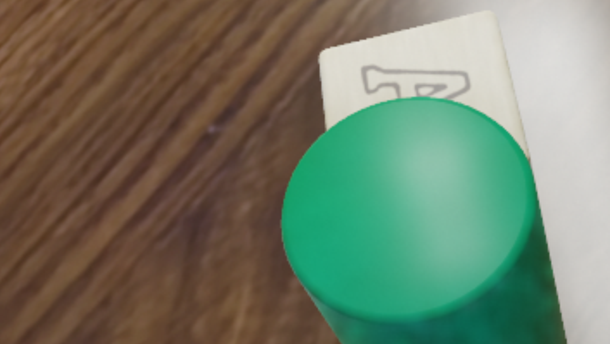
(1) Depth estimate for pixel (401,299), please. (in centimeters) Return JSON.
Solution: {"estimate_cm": 11.2}
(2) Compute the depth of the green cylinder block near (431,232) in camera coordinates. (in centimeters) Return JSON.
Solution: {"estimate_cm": 11.5}
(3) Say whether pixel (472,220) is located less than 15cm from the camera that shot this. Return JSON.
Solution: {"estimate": true}
